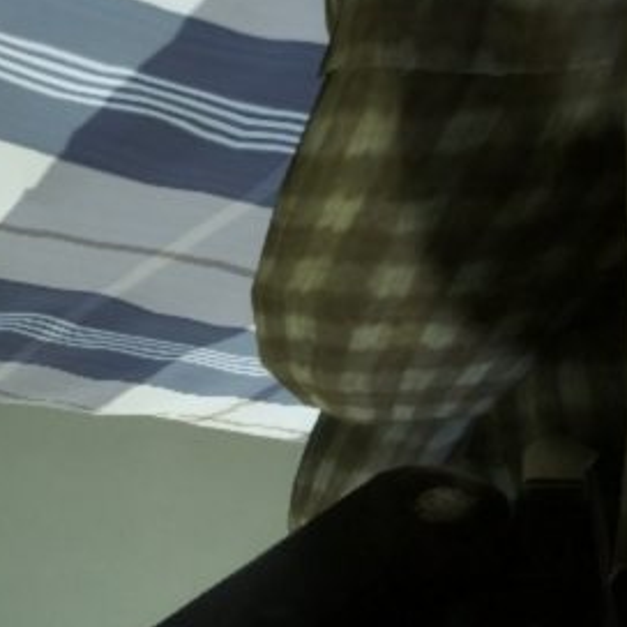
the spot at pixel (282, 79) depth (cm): 50.0
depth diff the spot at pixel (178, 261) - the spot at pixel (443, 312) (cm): 57.1
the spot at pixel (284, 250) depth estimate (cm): 13.2
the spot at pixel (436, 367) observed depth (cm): 13.8
